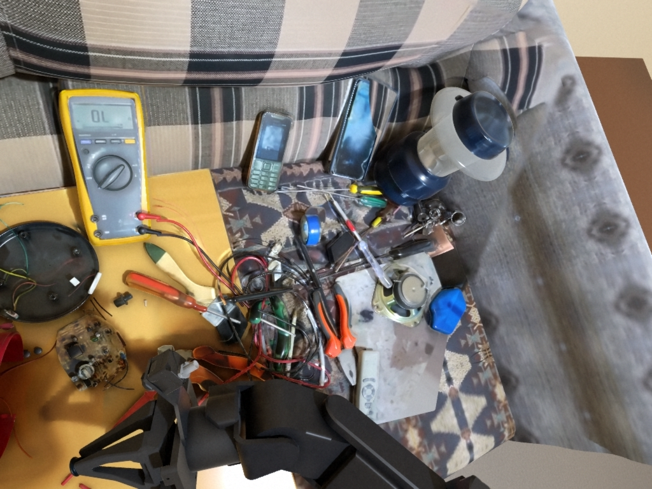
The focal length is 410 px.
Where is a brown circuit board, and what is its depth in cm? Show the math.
Pixel: (84, 346)
Endpoints: (85, 315), (97, 383)
Apparent size = √((97 - 85)² + (383 - 315)²) = 69 px
True size ≈ 8.1 cm
Distance from the camera = focal length × true size / apparent size = 410 × 8.1 / 69 = 48.1 cm
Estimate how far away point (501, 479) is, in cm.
120.9
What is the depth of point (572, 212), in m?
0.60
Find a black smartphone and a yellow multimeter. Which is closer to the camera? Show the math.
Black smartphone: at (351, 128), depth ≈ 67.2 cm
Yellow multimeter: at (106, 130), depth ≈ 47.6 cm
Compare the depths: 47.6 < 67.2
Closer to the camera: yellow multimeter
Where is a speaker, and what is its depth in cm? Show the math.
Pixel: (385, 303)
Endpoints: (392, 320), (410, 266)
Apparent size = √((410 - 392)² + (320 - 266)²) = 57 px
True size ≈ 10.2 cm
Distance from the camera = focal length × true size / apparent size = 410 × 10.2 / 57 = 73.4 cm
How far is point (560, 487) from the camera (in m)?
1.29
